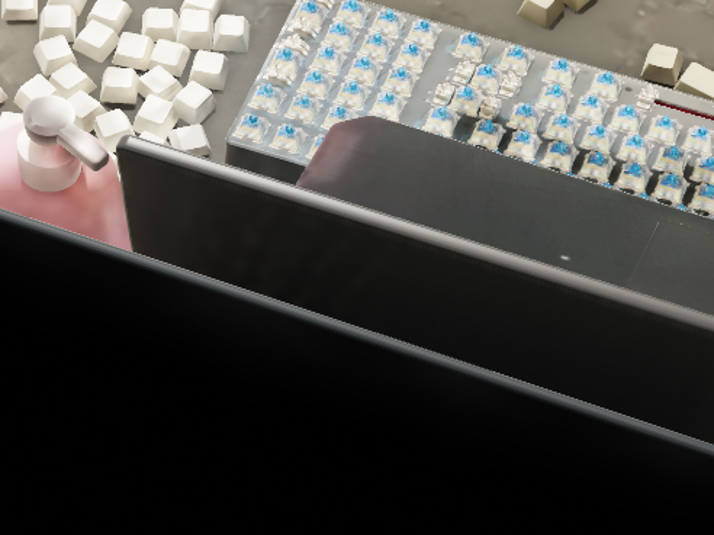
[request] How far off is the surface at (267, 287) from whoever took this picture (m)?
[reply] 2.05 metres.
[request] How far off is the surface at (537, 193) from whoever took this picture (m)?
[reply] 2.35 metres.
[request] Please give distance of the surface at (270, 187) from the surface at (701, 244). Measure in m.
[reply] 0.41 metres.
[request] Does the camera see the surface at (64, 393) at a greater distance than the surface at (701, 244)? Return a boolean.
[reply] False
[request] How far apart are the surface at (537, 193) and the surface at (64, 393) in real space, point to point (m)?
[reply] 0.41 metres.
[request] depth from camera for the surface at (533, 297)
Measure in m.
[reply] 1.97 metres.
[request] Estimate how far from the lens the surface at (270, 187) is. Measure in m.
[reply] 1.97 metres.
